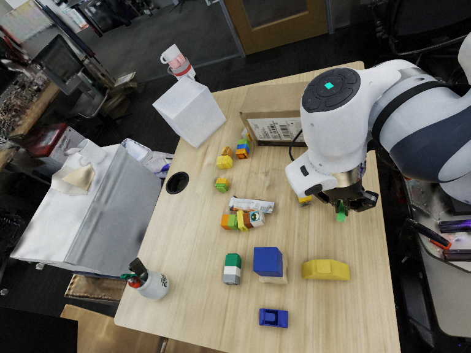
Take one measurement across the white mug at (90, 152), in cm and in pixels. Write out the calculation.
Real size ~ 10.3 cm
Edge pixels: (81, 166), (96, 144)
Size in the image = sqrt((96 - 81)**2 + (166 - 144)**2) = 27 px
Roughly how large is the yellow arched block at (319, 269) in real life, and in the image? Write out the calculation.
Real size ~ 10.0 cm
Edge pixels: (301, 269), (348, 269)
Size in the image = 348 - 301 = 47 px
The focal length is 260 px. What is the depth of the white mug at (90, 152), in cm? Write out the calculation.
Depth = focal length * real size / size in the image = 260 * 10.3 / 27 = 99.2 cm
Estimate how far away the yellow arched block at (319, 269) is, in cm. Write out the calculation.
Depth = focal length * real size / size in the image = 260 * 10.0 / 47 = 55.3 cm
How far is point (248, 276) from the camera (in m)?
0.633
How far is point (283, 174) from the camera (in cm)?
75.2
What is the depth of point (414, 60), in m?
1.811
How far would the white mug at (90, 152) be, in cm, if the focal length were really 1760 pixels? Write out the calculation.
Depth = focal length * real size / size in the image = 1760 * 10.3 / 27 = 671.4 cm
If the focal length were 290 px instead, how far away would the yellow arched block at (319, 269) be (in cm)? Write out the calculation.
Depth = focal length * real size / size in the image = 290 * 10.0 / 47 = 61.7 cm
